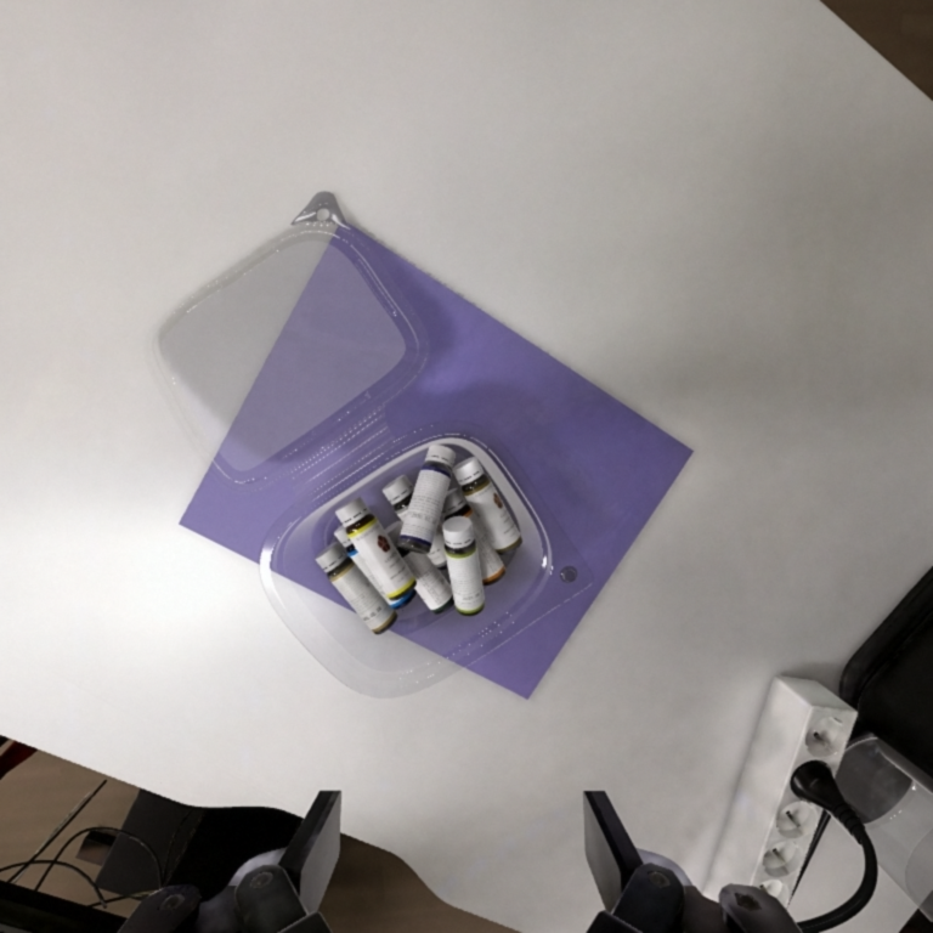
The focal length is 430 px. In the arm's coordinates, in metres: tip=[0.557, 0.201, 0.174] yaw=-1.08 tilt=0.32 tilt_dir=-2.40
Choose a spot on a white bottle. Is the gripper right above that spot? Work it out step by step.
White bottle: at (467, 589)
Where the gripper would land: (445, 589)
Error right in the picture ≈ 0.015 m
Error up in the picture ≈ 0.009 m
Picture right, in the arm's axes = (cos(yaw), sin(yaw)) = (cos(-1.08), sin(-1.08)) = (0.471, -0.882)
Picture up, in the arm's axes = (-sin(yaw), cos(yaw)) = (0.882, 0.471)
Move = error right × picture right + error up × picture up = 0.015 × (0.471, -0.882) + 0.009 × (0.882, 0.471) = (0.015, -0.009) m
New position = tip + move = (0.557, 0.201) + (0.015, -0.009) = (0.572, 0.192) m
Distance to move = √(0.015² + (-0.009)²) = 0.017 m
Lined up (within 0.02 m)? 0.017 < 0.02, so yes
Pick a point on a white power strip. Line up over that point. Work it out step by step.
White power strip: at (768, 837)
Where the gripper would land: (445, 589)
Error right in the picture ≈ 0.284 m
Error up in the picture ≈ -0.238 m
Picture right, in the arm's axes = (cos(yaw), sin(yaw)) = (cos(-1.08), sin(-1.08)) = (0.471, -0.882)
Picture up, in the arm's axes = (-sin(yaw), cos(yaw)) = (0.882, 0.471)
Move = error right × picture right + error up × picture up = 0.284 × (0.471, -0.882) + (-0.238) × (0.882, 0.471) = (-0.076, -0.363) m
New position = tip + move = (0.557, 0.201) + (-0.076, -0.363) = (0.481, -0.162) m
Distance to move = √((-0.076)² + (-0.363)²) = 0.371 m
Lined up to begin with (within 0.02 m)? 0.371 ≥ 0.02, so no
